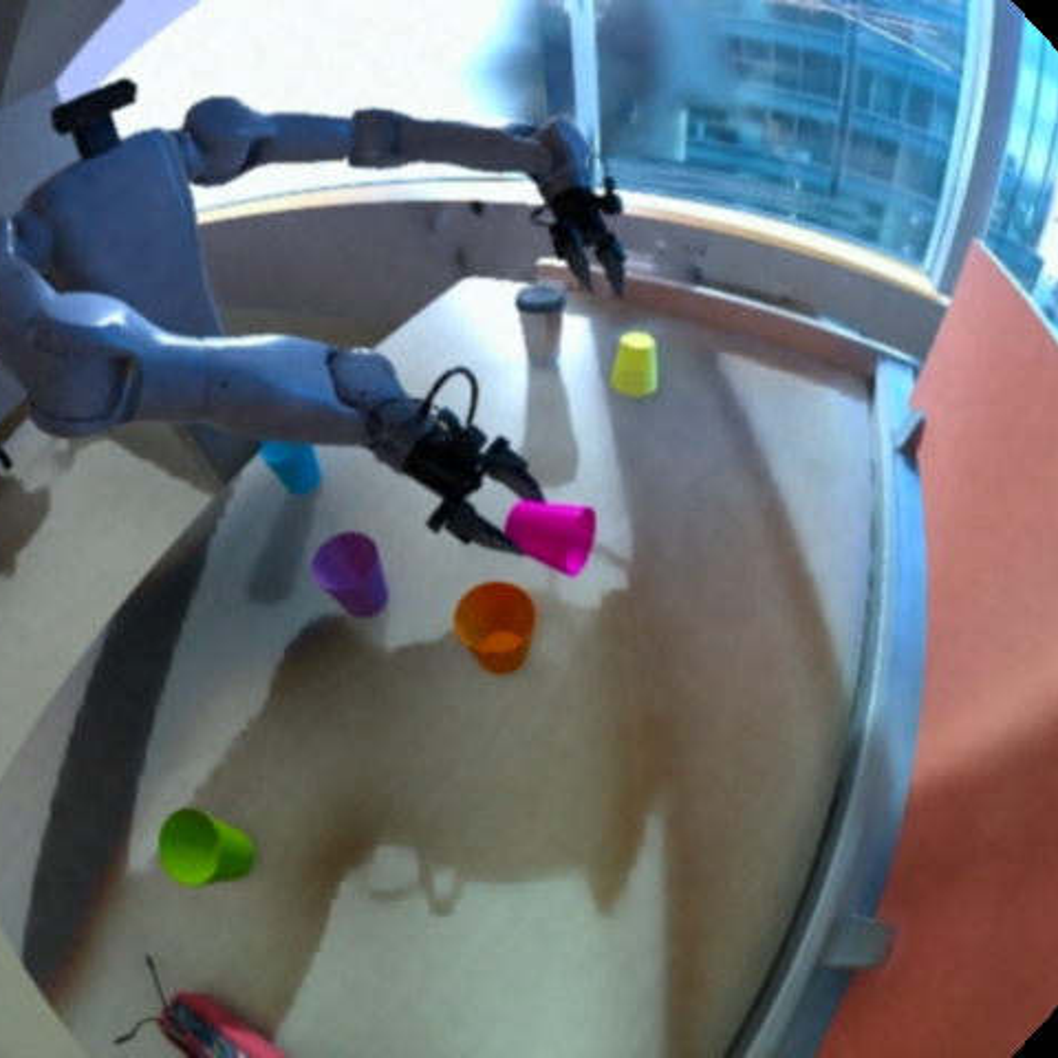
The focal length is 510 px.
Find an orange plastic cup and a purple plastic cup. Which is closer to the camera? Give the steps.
Orange plastic cup: pixel (481, 613), depth ≈ 51.8 cm
Purple plastic cup: pixel (351, 563), depth ≈ 57.9 cm
Comparison: 51.8 < 57.9
Closer: orange plastic cup
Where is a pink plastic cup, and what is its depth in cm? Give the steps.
Position in the image: (554, 527)
Endpoints: (545, 563), (553, 504)
Size in pixels = √((553 - 545)² + (563 - 504)²) = 60 px
Real size ≈ 6.2 cm
Distance = focal length · real size / size in pixels = 510 · 6.2 / 60 = 52.7 cm
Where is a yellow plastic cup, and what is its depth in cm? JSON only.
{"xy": [638, 362], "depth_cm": 73.1}
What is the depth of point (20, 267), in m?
0.30
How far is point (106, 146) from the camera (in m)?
0.36
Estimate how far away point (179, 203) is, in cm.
49.0
